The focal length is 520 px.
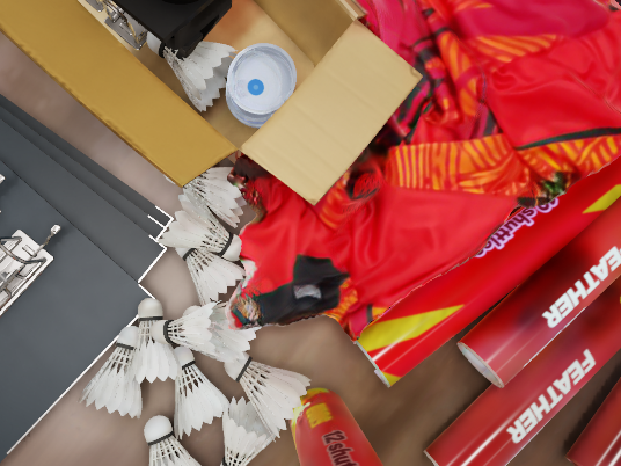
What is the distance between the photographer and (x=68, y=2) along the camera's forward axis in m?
0.375

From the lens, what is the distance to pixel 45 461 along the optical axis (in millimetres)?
511

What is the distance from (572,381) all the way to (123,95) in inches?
19.60

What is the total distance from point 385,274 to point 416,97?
175mm

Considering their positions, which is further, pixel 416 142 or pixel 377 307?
pixel 377 307

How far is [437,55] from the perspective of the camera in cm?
45.7

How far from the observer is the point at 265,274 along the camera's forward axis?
50.2 cm

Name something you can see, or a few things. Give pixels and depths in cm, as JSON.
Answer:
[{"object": "red shuttlecock tube", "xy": [607, 245], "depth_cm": 53.2}, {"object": "dark flat folder", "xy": [56, 139], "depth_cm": 50.7}, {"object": "white shuttlecock", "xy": [206, 399], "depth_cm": 50.4}, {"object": "silver metal ring mechanism", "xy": [6, 281], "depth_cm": 47.3}]

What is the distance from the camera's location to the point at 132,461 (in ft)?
1.717

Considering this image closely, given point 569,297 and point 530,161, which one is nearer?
point 530,161

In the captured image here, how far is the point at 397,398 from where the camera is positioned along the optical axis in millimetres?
566

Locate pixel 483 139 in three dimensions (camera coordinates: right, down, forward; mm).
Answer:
(155, -83, 466)

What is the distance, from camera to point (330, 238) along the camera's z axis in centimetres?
50.2

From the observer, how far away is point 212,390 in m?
0.516

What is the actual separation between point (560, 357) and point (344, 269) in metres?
0.240

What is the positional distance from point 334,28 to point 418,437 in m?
0.430

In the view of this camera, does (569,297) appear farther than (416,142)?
Yes

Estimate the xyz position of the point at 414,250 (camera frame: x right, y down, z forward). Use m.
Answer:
(0.101, 0.018, 0.509)
